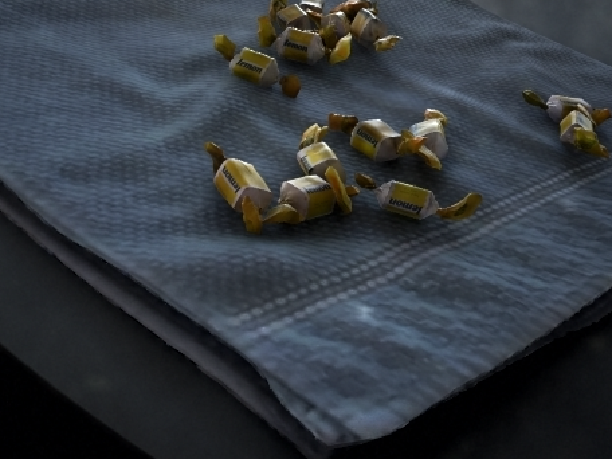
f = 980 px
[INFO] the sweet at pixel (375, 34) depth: 0.555 m
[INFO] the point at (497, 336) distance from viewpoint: 0.337 m
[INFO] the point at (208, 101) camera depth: 0.447 m
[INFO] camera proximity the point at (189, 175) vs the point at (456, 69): the point at (189, 175)
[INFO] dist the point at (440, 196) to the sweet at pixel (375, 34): 0.163 m
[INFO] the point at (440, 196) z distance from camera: 0.425 m
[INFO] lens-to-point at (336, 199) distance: 0.388 m
